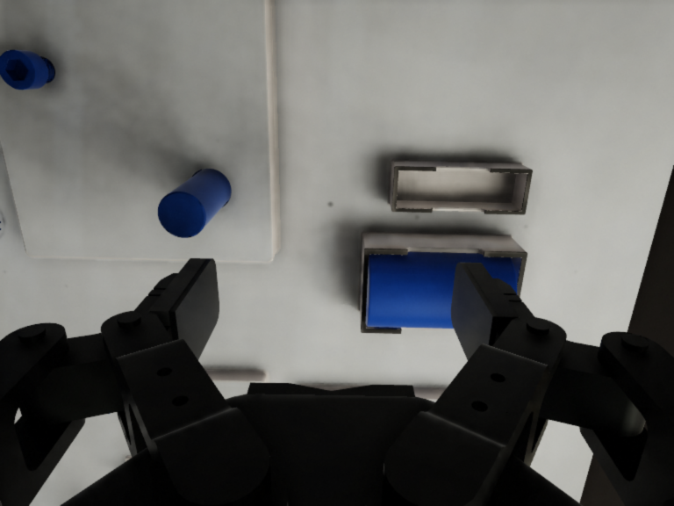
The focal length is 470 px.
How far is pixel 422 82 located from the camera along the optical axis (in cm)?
18.6

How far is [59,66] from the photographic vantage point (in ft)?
0.57

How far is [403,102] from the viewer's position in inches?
7.43

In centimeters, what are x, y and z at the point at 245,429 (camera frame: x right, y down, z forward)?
(-1.3, 2.4, 6.5)

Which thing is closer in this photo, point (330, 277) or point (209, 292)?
point (209, 292)

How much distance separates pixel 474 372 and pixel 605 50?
160mm

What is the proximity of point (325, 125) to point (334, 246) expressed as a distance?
0.174ft

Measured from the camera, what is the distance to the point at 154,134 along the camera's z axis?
0.18m

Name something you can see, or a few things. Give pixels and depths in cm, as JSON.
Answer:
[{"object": "blue bolt", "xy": [40, 72], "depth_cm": 16.3}, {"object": "blue cylinder", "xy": [185, 202], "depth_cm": 15.4}]

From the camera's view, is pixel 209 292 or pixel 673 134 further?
pixel 673 134

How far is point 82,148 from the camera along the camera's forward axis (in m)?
0.18

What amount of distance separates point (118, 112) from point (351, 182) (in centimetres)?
9.5

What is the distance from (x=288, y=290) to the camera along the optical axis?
0.22 m

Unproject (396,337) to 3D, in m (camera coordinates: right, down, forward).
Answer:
(0.029, 0.041, 0.228)

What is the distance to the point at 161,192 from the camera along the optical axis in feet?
0.62

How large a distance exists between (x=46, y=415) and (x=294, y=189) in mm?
127

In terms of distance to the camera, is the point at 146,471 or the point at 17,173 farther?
the point at 17,173

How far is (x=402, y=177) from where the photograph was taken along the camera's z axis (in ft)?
0.66
